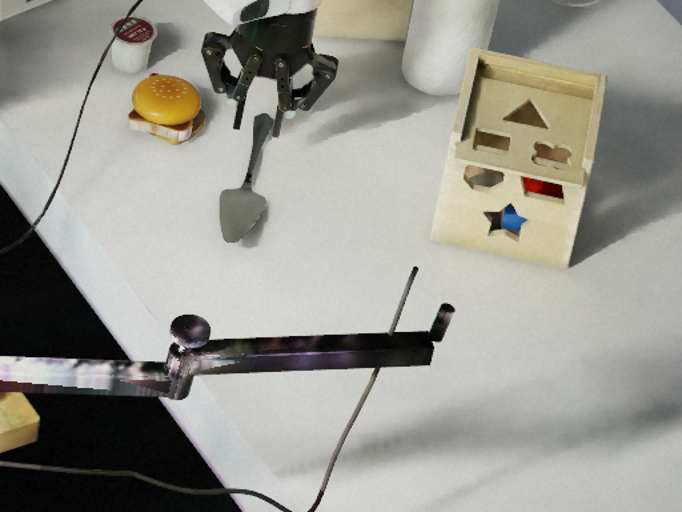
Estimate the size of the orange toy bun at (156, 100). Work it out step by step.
True size ≈ 7.0 cm
Edge pixels: (132, 100), (201, 100)
Size in the image = 201 - 132 = 69 px
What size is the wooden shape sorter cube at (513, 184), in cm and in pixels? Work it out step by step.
True size ≈ 19.7 cm
Edge pixels: (499, 254), (540, 61)
Size in the image = √((540 - 499)² + (254 - 61)²) = 197 px
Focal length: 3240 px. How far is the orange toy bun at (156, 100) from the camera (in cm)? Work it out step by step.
Distance from the camera = focal length · true size / size in the image = 3240 · 7.0 / 69 = 328.7 cm
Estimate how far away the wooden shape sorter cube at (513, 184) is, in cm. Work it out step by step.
Distance from the camera = focal length · true size / size in the image = 3240 · 19.7 / 197 = 324.0 cm
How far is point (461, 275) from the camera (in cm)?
320.5
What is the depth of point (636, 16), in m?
3.56
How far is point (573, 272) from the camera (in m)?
3.23
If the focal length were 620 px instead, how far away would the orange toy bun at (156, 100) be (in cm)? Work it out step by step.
Distance from the camera = focal length · true size / size in the image = 620 · 7.0 / 69 = 62.9 cm
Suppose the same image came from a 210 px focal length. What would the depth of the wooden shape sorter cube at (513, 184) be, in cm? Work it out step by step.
Distance from the camera = focal length · true size / size in the image = 210 · 19.7 / 197 = 21.0 cm
